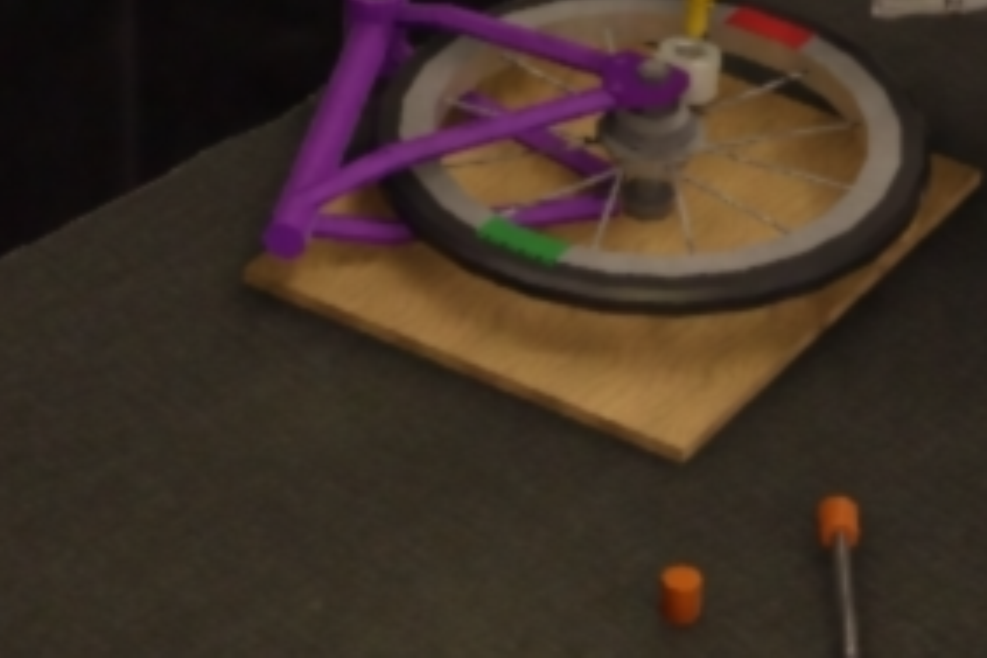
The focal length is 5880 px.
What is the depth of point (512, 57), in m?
2.96
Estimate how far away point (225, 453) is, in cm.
275.8
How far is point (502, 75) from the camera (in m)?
3.02
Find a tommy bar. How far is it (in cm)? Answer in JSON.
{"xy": [845, 530], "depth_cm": 269.6}
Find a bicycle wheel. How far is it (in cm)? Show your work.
Location: (680, 194)
Edges: (332, 70), (864, 290)
Size in the image = sqrt((864 - 332)**2 + (290 - 70)**2) = 576 px
Real size ~ 28.7 cm
Distance from the camera = focal length * real size / size in the image = 5880 * 28.7 / 576 = 293.0 cm
